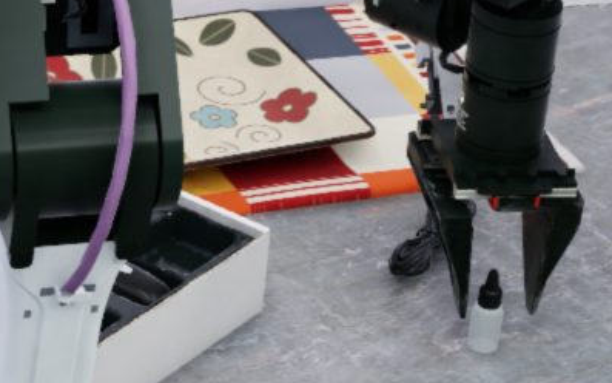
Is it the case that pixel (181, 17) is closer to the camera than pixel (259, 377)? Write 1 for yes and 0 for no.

0

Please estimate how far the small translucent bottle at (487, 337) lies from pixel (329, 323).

0.11 metres.

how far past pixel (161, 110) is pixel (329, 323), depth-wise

0.60 metres.

